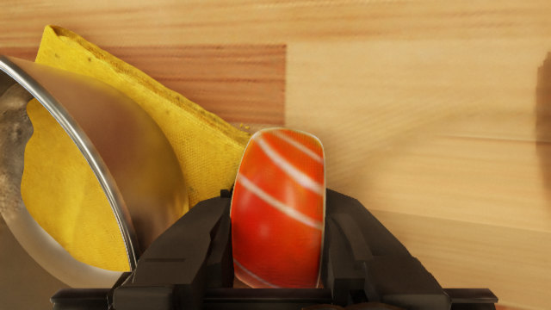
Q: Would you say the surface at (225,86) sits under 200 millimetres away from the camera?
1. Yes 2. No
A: 1
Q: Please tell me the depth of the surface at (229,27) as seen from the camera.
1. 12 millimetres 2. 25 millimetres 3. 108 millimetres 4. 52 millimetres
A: 3
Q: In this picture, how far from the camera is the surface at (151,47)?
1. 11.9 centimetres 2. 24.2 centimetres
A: 1
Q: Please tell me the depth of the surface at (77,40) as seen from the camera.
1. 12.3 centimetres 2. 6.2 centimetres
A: 1
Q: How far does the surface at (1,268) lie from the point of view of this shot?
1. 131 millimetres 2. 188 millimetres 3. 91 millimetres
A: 1
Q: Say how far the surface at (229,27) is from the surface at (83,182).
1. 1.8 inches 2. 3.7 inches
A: 2
